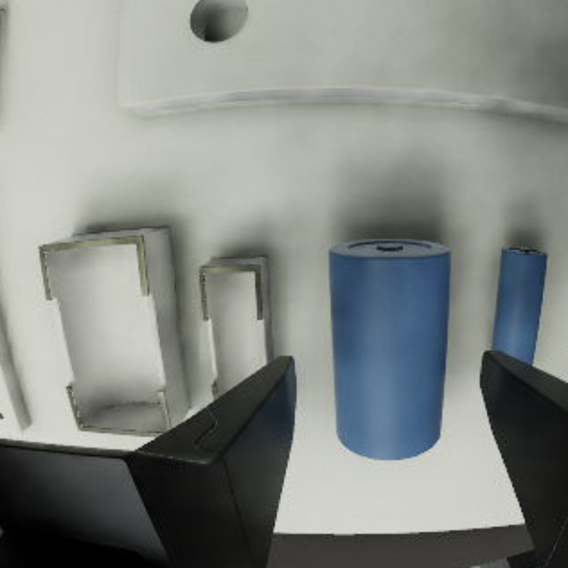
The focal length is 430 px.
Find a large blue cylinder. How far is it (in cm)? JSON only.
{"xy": [367, 299], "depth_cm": 10.4}
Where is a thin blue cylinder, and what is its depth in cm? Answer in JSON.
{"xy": [516, 302], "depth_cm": 12.4}
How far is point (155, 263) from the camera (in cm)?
11.8
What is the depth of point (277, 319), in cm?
13.9
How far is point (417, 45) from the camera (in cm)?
9.7
